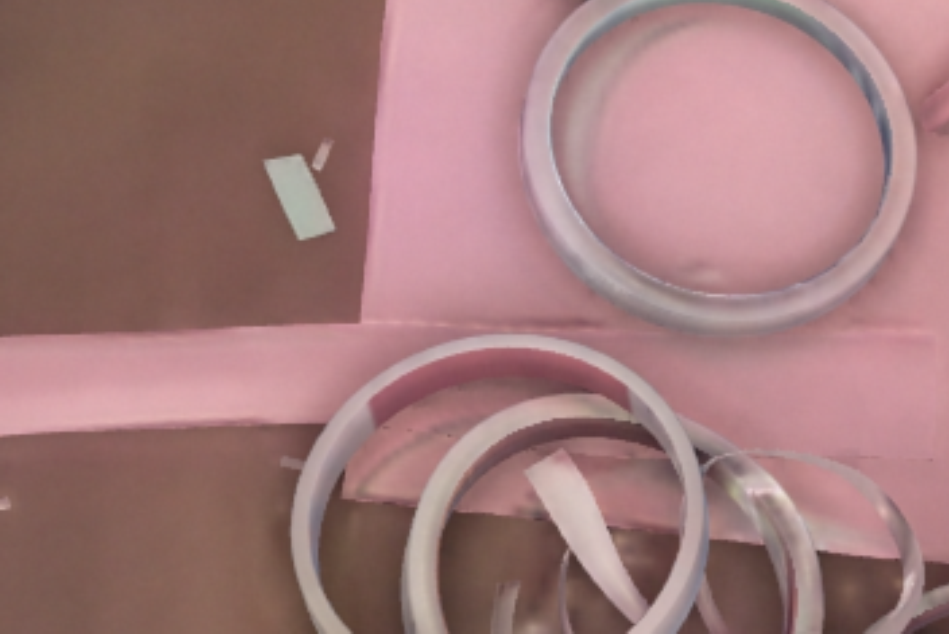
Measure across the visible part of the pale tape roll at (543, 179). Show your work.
Actual size ≈ 8.9 cm
Edge pixels: (517, 151), (915, 151)
Size in the image = 915 − 517 = 398 px
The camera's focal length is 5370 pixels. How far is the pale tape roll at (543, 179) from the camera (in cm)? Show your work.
Distance from the camera = focal length × actual size / size in the image = 5370 × 8.9 / 398 = 120.1 cm
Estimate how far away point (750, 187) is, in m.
1.195
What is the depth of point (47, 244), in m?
1.168
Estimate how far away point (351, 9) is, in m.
1.203
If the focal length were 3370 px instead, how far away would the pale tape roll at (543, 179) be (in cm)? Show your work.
Distance from the camera = focal length × actual size / size in the image = 3370 × 8.9 / 398 = 75.4 cm
